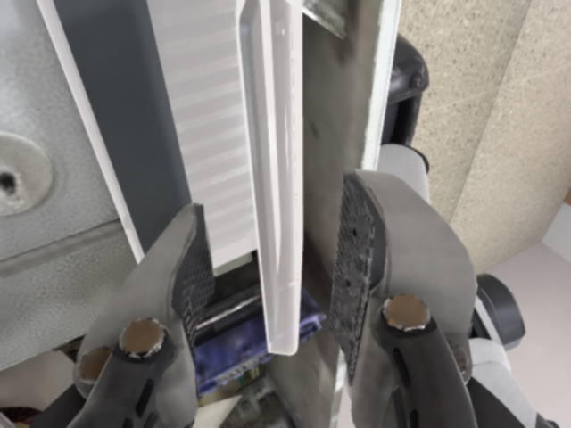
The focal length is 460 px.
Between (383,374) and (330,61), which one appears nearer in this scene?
(383,374)

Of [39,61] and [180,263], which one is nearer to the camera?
[180,263]

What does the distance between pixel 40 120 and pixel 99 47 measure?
0.03 meters

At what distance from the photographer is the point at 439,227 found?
0.09m

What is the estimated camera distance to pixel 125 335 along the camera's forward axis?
0.08 m

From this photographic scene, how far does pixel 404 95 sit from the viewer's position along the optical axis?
1082mm

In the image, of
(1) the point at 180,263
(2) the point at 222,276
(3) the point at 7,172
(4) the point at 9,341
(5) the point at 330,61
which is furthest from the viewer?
(2) the point at 222,276

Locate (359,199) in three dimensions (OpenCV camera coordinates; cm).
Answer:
(1.5, -0.3, 9.4)

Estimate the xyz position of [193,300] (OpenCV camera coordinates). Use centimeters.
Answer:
(-2.3, 2.1, 11.2)

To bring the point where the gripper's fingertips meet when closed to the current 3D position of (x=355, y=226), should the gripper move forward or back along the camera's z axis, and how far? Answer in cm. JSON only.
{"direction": "back", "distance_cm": 3.2}

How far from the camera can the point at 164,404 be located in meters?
0.09

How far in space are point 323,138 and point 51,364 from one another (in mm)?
191

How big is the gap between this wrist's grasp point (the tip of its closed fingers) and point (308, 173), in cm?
16.5

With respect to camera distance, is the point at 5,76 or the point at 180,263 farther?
the point at 5,76

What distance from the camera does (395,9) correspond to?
6.92 inches

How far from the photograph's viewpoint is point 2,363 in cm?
18.5

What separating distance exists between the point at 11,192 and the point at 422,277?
13.3cm

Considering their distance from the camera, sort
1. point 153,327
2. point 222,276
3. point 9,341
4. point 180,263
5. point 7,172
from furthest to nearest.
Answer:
point 222,276
point 9,341
point 7,172
point 180,263
point 153,327

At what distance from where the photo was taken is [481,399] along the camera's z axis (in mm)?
87

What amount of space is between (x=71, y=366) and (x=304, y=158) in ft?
0.59

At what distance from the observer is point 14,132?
0.446 ft

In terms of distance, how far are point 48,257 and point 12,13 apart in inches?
3.30

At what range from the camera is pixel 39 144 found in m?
0.14

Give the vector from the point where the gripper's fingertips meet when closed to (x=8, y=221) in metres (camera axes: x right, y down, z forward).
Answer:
(-0.088, 0.004, 0.020)

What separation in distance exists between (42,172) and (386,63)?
137mm

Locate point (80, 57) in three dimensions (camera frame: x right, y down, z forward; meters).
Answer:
(-0.054, -0.041, 0.121)

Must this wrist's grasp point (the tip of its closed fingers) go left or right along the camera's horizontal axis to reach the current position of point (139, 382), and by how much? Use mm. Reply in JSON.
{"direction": "left", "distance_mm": 20}
